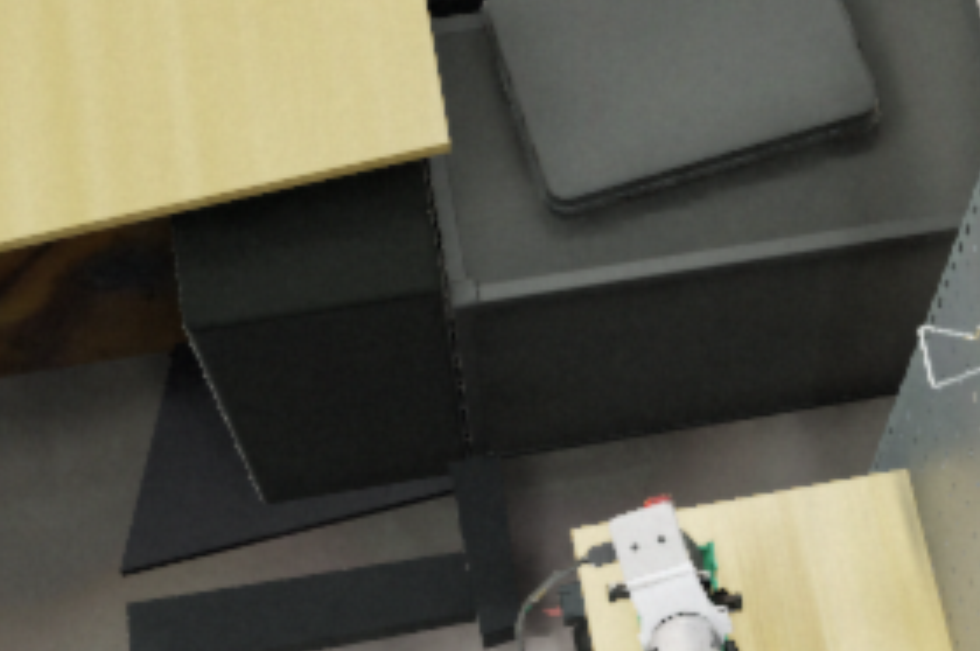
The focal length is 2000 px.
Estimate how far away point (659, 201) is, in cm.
195.4
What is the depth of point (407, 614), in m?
2.246
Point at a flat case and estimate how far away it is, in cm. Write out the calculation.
Pixel: (659, 57)
Edge pixels: (511, 111), (846, 12)
Apparent size = sqrt((846 - 511)**2 + (111 - 12)**2) = 349 px
Real size ~ 34.5 cm
Depth = focal length * real size / apparent size = 2000 * 34.5 / 349 = 197.7 cm
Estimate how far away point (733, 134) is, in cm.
192.4
